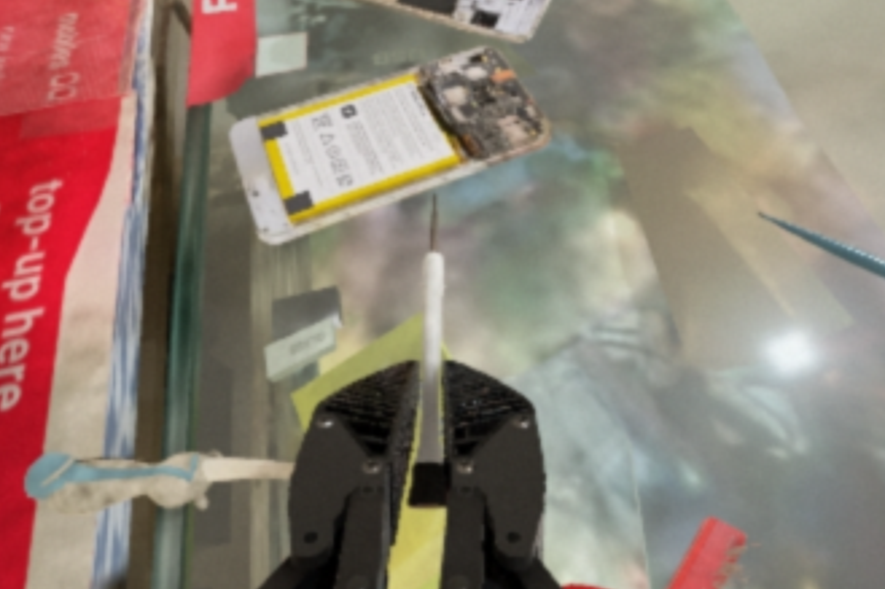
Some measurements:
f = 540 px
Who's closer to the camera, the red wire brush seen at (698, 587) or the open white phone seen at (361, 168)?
The nearer one is the red wire brush.
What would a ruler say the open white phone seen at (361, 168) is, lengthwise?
I'd put the open white phone seen at (361, 168) at 13.9 centimetres.
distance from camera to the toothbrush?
I'd say 19.4 centimetres.
